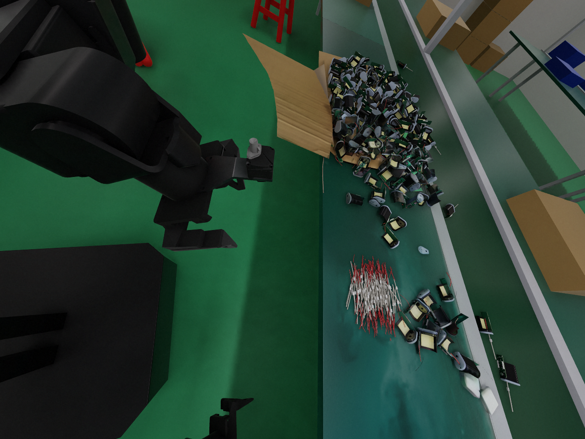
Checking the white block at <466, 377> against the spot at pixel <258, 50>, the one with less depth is the white block at <466, 377>.
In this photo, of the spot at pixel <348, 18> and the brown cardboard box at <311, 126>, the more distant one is the spot at pixel <348, 18>.
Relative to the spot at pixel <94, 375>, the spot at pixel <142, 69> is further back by 849mm.
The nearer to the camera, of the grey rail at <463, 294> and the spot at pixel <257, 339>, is the grey rail at <463, 294>.
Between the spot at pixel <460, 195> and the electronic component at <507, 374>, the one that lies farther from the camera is the spot at pixel <460, 195>.
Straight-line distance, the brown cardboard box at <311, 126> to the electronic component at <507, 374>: 806mm.
